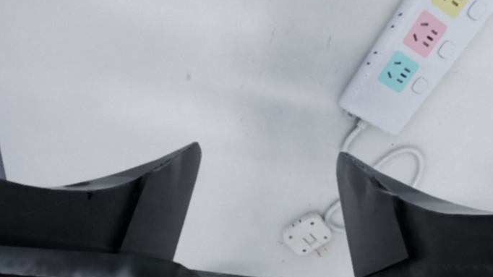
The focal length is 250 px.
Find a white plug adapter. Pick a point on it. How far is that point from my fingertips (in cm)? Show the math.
Where the fingertips would meet: pixel (267, 146), depth ≈ 14.7 cm
White plug adapter: pixel (316, 233), depth ≈ 38.1 cm
Ahead = object depth − fingertip depth = 38.1 − 14.7 = 23.4 cm
Right of the fingertips ≈ 7.7 cm
Down from the fingertips ≈ 12.6 cm
Total distance = √(ahead² + right² + down²) = √(23.4² + 7.7² + 12.6²) = 27.7 cm
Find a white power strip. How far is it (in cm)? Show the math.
Position in the image: (431, 20)
Edge pixels: (391, 17), (452, 65)
Size in the image = √((452 − 391)² + (65 − 17)²) = 78 px
Actual size ≈ 8.4 cm
Distance = focal length × actual size / size in the image = 250 × 8.4 / 78 = 26.9 cm
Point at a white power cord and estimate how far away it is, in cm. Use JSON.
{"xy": [393, 153], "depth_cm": 34.2}
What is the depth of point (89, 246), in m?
0.072
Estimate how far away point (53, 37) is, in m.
0.271
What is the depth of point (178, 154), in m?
0.126
